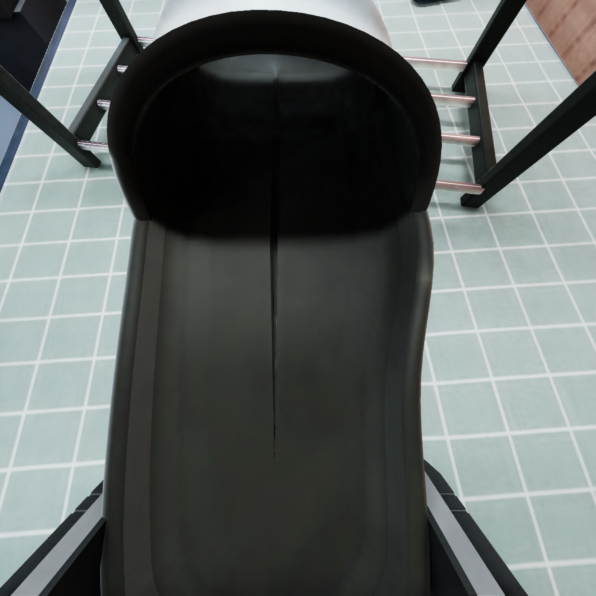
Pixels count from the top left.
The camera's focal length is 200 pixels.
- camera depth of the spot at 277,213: 83 mm
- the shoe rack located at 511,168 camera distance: 163 mm
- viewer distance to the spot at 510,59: 268 mm
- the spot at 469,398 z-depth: 159 mm
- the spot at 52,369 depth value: 167 mm
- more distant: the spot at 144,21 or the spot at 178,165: the spot at 144,21
